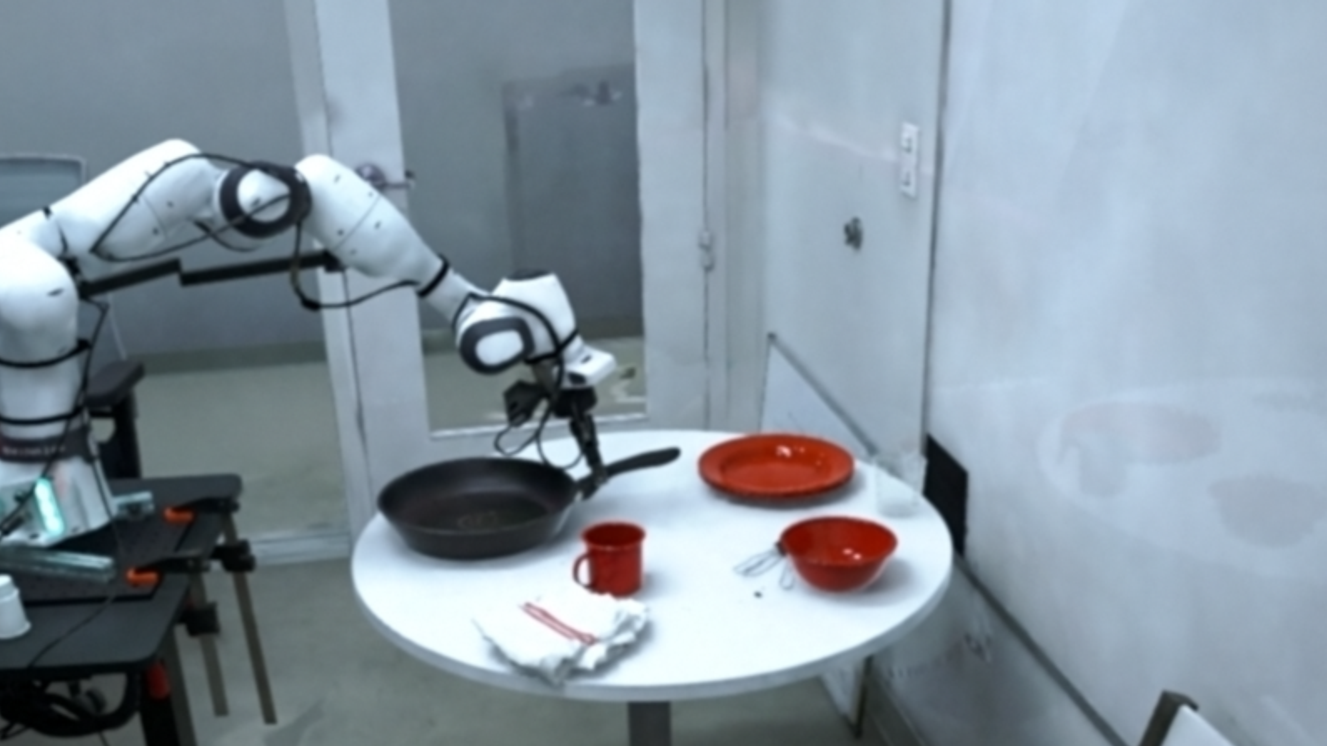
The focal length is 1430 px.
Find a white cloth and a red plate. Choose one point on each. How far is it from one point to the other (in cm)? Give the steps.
White cloth: pixel (529, 645), depth ≈ 181.5 cm
Red plate: pixel (805, 463), depth ≈ 242.0 cm
Difference in the image plane ≈ 49.8 cm
Depth difference = 242.0 − 181.5 = 60.5 cm
Total distance = √(difference in the image plane² + depth difference²) = √(49.8² + 60.5²) = 78.4 cm
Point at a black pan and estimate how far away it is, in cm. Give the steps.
Location: (491, 521)
Opposite edges: (377, 508), (570, 508)
Apparent size = 570 − 377 = 193 px
Actual size ≈ 30.0 cm
Distance from the camera = focal length × actual size ÷ apparent size = 1430 × 30.0 ÷ 193 = 222.3 cm
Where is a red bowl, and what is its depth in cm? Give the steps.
Location: (817, 539)
Opposite edges: (786, 554), (891, 554)
Apparent size = 891 − 786 = 105 px
Actual size ≈ 14.4 cm
Distance from the camera = focal length × actual size ÷ apparent size = 1430 × 14.4 ÷ 105 = 196.1 cm
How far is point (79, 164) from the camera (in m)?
3.210
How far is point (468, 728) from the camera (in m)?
3.087
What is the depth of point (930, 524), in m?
2.200
